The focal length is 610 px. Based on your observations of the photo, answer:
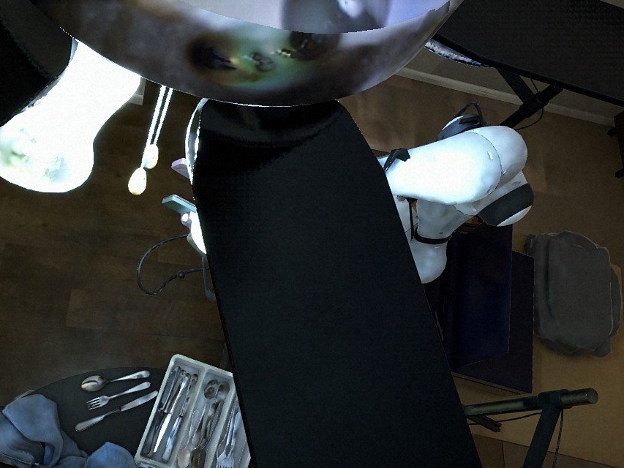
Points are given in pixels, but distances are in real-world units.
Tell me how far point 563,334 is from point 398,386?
1.720 metres

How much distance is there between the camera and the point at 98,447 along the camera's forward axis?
153.3 cm

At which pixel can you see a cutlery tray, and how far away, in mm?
(183, 436), 1574 mm

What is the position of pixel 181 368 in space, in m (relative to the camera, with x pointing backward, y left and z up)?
(-1.670, 0.360, -0.373)

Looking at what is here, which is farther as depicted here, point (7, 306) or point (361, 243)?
point (7, 306)

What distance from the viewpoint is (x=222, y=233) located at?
0.999 ft

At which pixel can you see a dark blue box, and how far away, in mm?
(482, 284), 1631 mm

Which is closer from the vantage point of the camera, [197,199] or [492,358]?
[197,199]

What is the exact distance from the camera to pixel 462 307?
1.704 meters

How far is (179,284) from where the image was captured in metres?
2.496

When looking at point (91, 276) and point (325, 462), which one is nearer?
point (325, 462)

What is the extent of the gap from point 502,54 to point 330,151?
0.152 m

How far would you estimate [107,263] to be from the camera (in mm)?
2418

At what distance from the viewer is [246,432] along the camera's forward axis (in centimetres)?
28.2

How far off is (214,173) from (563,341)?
1800 mm

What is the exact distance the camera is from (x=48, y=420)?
4.861 feet

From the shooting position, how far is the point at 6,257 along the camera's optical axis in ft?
7.508

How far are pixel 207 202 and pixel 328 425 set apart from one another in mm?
127

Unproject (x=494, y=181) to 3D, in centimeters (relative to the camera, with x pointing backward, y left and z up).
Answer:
(-96.1, -28.6, 8.2)
